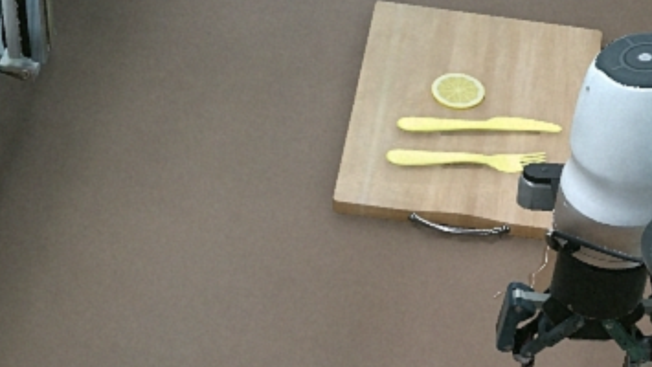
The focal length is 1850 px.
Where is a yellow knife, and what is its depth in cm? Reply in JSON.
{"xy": [500, 122], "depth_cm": 194.5}
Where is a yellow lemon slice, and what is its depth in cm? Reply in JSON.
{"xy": [465, 98], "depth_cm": 196.6}
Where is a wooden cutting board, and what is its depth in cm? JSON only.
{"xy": [491, 50], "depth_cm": 203.2}
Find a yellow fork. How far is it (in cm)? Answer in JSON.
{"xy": [430, 158], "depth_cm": 189.0}
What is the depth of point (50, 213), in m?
1.809
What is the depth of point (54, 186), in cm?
183.6
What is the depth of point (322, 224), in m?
1.841
